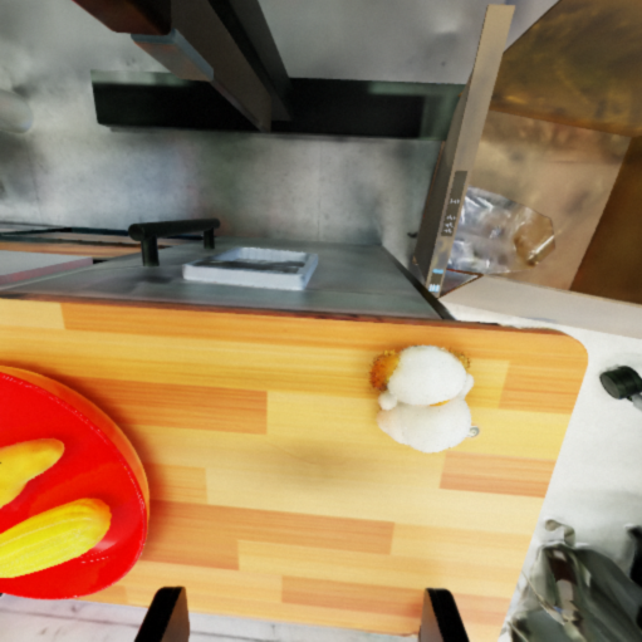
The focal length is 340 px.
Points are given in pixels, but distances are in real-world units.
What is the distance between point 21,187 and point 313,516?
0.899m

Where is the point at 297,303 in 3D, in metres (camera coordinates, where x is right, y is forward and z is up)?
(-0.018, 0.255, 0.013)

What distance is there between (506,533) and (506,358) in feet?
0.410

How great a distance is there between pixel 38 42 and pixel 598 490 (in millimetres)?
1611

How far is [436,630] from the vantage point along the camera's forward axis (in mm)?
89

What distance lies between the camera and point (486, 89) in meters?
0.309

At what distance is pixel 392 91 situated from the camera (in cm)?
59.5

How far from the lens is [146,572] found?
10.01 inches

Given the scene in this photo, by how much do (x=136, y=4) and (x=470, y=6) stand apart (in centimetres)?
76.0

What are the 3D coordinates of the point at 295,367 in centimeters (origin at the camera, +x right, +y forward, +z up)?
(-1.4, 19.3, -2.6)

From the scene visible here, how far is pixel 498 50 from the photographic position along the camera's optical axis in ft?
0.981

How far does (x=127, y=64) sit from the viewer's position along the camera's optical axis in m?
0.636

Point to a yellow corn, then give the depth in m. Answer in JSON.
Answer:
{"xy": [76, 529], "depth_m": 0.202}

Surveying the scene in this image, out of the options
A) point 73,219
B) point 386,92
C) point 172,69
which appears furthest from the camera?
point 73,219

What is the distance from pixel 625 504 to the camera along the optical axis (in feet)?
2.976

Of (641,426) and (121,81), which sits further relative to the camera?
(641,426)

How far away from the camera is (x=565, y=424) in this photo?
19.3 cm

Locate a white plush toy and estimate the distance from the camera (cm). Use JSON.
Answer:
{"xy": [430, 393], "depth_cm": 15.2}

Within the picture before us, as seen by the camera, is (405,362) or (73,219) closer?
(405,362)
